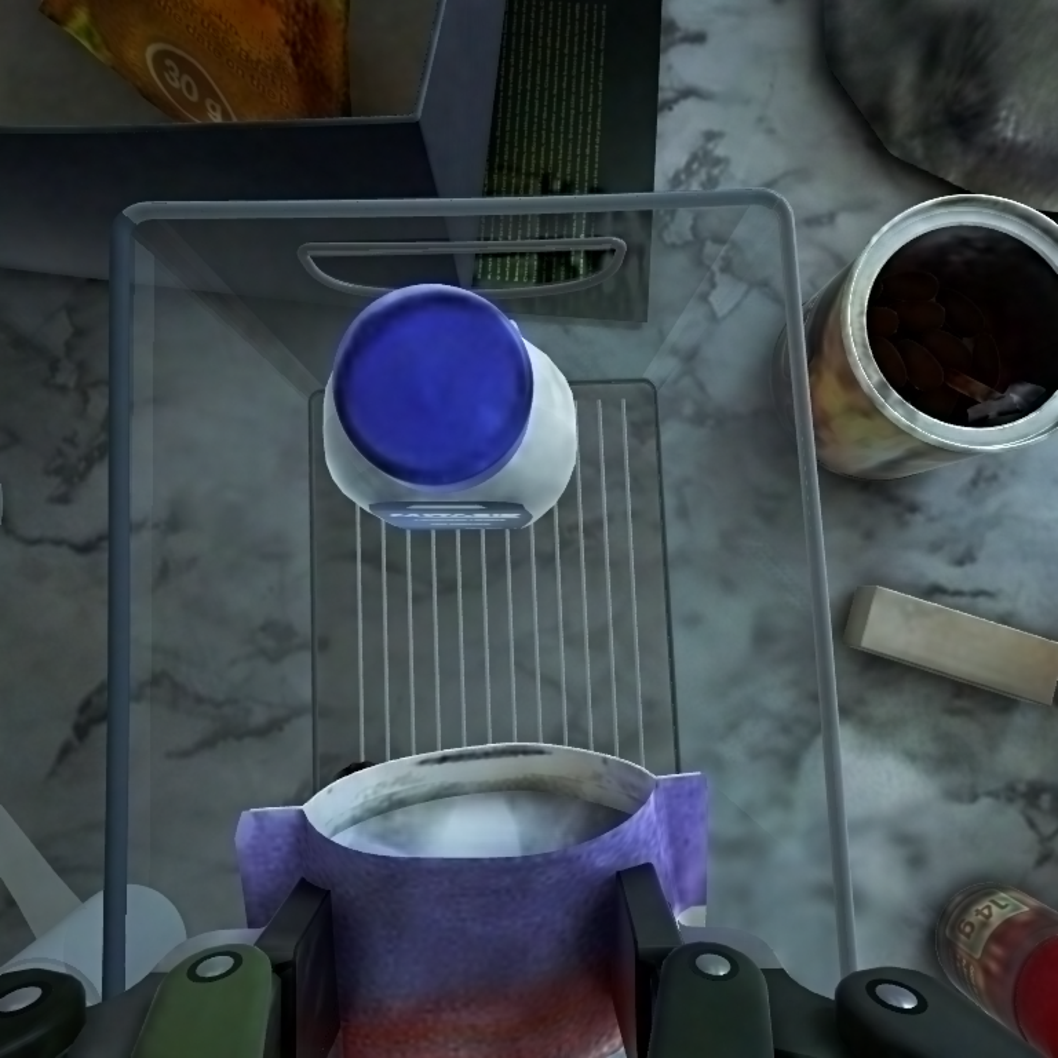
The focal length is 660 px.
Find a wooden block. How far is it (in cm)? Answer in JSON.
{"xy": [1024, 663], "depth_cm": 25.1}
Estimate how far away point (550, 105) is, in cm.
28.1
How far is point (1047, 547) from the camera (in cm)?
27.1
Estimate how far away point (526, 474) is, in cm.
15.2
